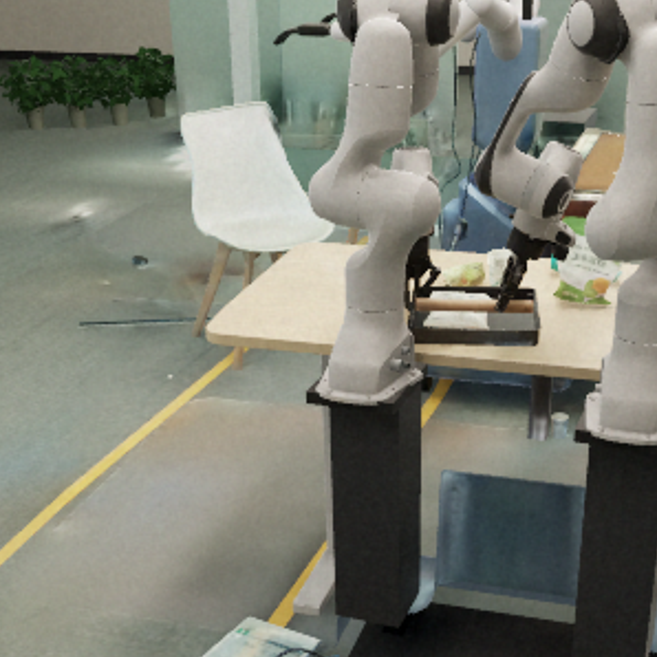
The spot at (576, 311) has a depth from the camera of 259 centimetres.
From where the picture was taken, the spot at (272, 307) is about 267 centimetres away.
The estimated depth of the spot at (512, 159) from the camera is 223 centimetres.
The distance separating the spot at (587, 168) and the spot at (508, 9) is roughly 54 centimetres.
